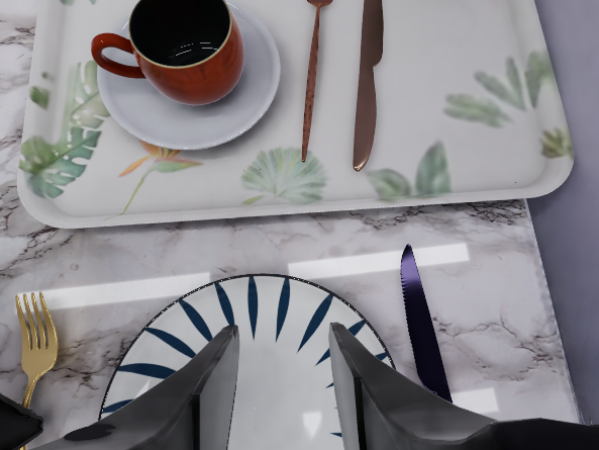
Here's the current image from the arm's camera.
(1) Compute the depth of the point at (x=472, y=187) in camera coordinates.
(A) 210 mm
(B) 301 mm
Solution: (B) 301 mm
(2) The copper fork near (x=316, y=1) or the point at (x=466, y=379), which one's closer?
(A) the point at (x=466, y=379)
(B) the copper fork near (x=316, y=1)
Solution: (A) the point at (x=466, y=379)
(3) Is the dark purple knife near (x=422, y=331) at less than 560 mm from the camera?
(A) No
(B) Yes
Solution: (B) Yes
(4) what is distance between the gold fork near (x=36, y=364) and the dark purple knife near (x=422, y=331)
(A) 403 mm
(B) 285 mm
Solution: (B) 285 mm
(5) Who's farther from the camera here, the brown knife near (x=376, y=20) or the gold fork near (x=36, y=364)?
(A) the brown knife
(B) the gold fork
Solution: (A) the brown knife
